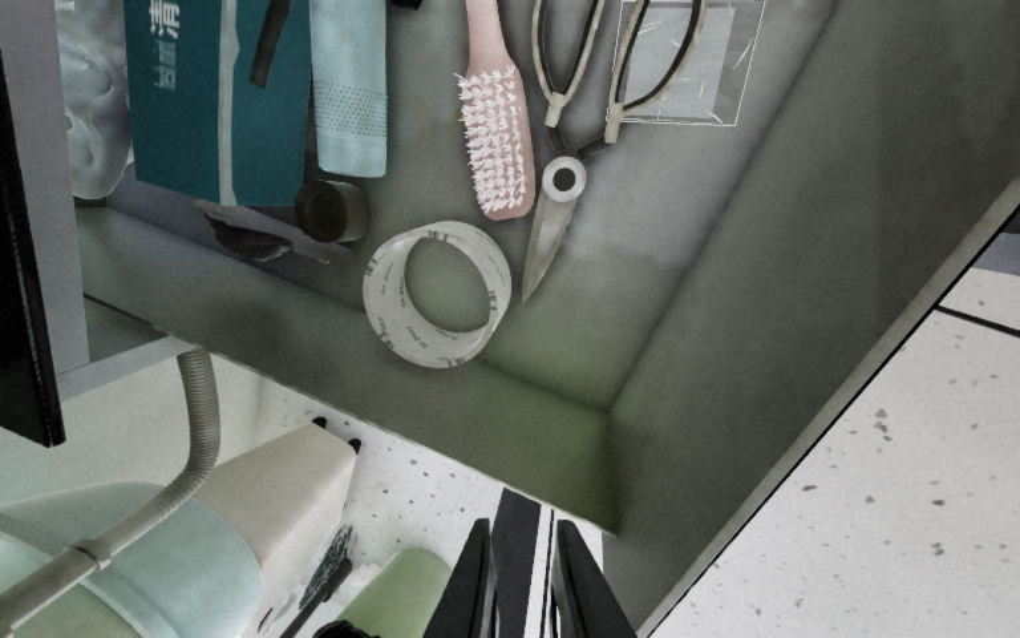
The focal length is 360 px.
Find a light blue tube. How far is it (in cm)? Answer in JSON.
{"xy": [343, 39], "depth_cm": 17.3}
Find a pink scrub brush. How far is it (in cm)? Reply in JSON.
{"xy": [493, 95], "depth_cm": 19.3}
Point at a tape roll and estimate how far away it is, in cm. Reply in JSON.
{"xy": [380, 279], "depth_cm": 21.5}
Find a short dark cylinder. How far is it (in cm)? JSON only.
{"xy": [339, 201], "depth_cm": 21.2}
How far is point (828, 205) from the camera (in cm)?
11.5
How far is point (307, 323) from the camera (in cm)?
22.7
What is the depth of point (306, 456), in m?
0.767
